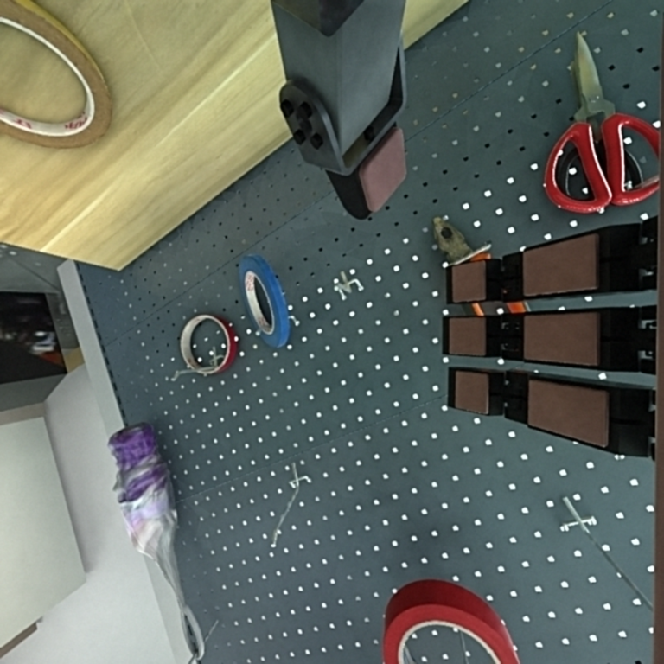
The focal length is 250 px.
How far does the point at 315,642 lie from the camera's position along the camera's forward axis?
0.333 meters

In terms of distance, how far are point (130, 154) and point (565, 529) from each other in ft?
2.025

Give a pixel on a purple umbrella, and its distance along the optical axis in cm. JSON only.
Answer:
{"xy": [133, 449], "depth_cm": 36.2}

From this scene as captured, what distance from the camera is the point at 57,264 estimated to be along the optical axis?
1.128m

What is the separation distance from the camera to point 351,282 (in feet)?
1.056

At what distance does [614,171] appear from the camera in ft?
0.752

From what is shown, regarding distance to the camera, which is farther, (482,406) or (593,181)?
(593,181)

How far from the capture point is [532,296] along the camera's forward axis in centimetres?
13.4

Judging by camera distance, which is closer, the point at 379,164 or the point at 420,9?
the point at 379,164

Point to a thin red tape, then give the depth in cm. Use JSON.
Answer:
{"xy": [185, 344], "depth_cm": 39.4}

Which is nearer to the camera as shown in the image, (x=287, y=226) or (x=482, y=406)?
(x=482, y=406)

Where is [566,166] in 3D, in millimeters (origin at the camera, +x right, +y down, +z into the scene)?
(231, -163, 250)

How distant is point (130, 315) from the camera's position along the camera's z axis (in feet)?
1.473

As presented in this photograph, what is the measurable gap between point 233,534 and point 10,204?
1.640ft

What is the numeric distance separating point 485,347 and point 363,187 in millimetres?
119

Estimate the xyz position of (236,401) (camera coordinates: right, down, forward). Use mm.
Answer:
(-142, 104, 379)

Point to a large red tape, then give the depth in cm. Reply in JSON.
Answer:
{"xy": [460, 613], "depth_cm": 20.7}

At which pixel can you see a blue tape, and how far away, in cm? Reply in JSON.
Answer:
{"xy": [271, 283], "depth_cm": 26.6}

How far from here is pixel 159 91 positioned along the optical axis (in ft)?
0.824

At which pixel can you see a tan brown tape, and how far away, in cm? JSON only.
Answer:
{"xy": [59, 137], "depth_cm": 24.2}

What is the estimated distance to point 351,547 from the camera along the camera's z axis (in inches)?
12.70

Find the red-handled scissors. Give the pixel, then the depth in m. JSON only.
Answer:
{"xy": [596, 105], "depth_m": 0.236}

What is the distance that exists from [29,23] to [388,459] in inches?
19.17
